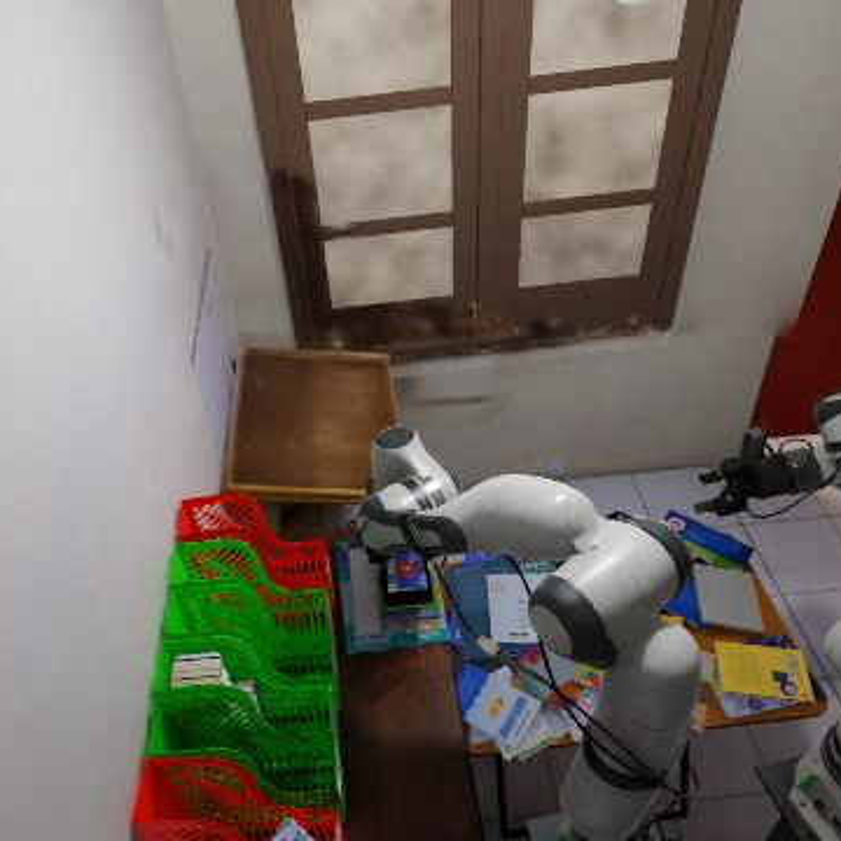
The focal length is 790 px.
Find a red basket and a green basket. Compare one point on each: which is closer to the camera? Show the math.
Red basket: pixel (192, 529), depth ≈ 146.9 cm
Green basket: pixel (176, 746), depth ≈ 120.1 cm
Comparison: 120.1 < 146.9
Answer: green basket
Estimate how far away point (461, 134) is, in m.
2.03
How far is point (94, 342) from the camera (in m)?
1.07
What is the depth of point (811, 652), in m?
2.35
